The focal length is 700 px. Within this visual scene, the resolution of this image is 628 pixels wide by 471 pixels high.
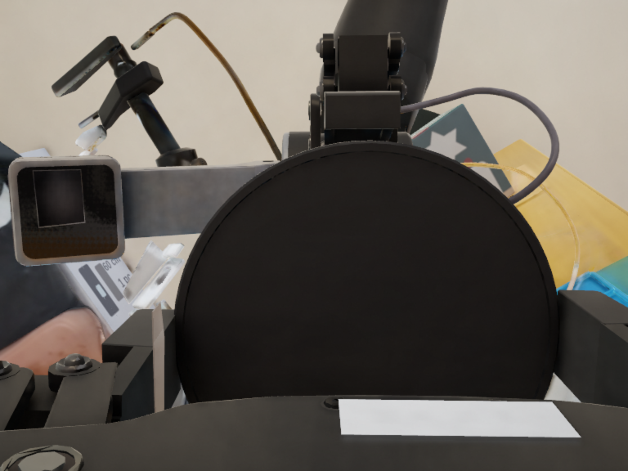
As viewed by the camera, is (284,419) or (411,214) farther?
(411,214)

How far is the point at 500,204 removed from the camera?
4.57 inches

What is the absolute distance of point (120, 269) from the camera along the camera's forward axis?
1.160 meters

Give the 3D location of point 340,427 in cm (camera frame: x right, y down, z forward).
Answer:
(0.2, 1.7, 6.0)

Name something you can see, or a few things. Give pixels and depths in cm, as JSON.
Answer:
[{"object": "angular white bracket", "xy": [154, 262], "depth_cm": 72.6}, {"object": "black stand", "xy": [130, 90], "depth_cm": 54.5}, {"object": "thin brown cable", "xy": [163, 21], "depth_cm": 49.2}]

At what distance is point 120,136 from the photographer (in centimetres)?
113.4

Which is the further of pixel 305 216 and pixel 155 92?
pixel 155 92

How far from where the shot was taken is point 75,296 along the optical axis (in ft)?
3.317

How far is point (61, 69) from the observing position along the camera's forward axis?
1118mm

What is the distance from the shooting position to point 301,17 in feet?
3.458

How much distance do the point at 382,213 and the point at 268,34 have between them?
1000 millimetres

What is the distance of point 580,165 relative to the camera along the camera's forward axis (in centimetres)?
105.9

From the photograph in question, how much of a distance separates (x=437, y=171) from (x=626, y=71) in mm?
1028

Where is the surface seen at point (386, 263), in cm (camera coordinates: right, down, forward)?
(1.2, 0.5, 11.8)

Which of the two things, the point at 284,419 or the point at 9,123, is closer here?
the point at 284,419

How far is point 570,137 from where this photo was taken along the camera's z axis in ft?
3.447

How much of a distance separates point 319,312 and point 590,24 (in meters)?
1.026

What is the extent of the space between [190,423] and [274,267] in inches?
2.32
